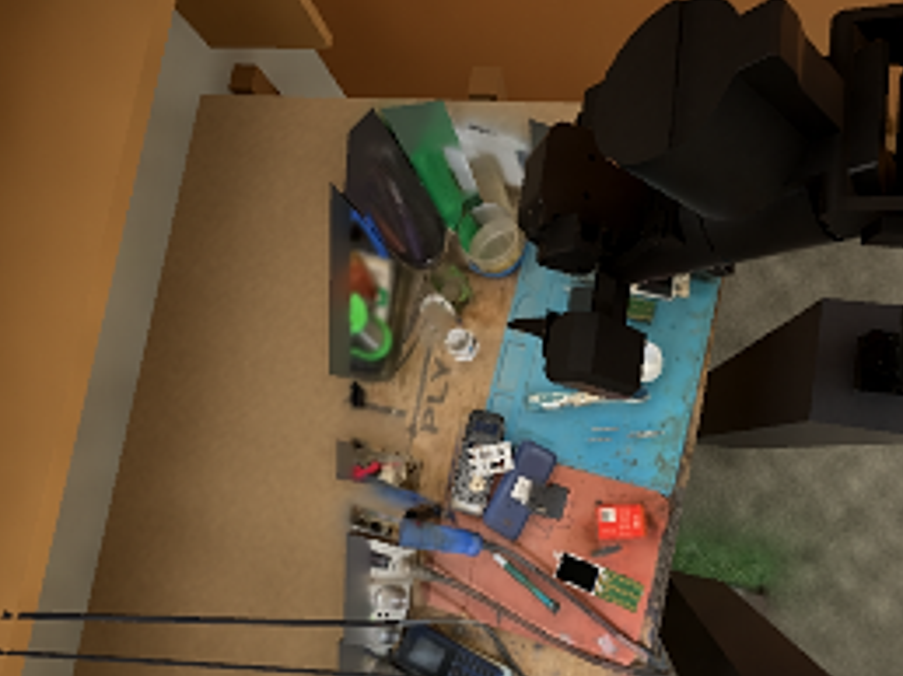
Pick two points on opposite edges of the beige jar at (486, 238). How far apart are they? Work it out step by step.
Real span ≈ 8.4 cm
Endpoints: (465, 217), (514, 266)
Apparent span = √((514 − 465)² + (266 − 217)²) = 69 px
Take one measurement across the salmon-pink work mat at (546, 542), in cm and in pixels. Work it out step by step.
Real span ≈ 24.9 cm
Endpoints: (441, 518), (653, 567)
Apparent span = √((653 − 441)² + (567 − 518)²) = 218 px
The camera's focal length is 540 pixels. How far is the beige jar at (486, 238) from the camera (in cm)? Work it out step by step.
Depth = focal length × real span / apparent span = 540 × 8.4 / 69 = 65.7 cm
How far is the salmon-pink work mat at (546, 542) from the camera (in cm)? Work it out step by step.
Depth = focal length × real span / apparent span = 540 × 24.9 / 218 = 61.7 cm
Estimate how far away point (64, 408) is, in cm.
45.9
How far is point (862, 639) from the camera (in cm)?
123.4
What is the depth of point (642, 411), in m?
0.62
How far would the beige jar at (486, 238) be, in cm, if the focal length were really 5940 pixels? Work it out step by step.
Depth = focal length × real span / apparent span = 5940 × 8.4 / 69 = 723.1 cm
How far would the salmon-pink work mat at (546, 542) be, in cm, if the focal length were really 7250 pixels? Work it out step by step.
Depth = focal length × real span / apparent span = 7250 × 24.9 / 218 = 828.1 cm
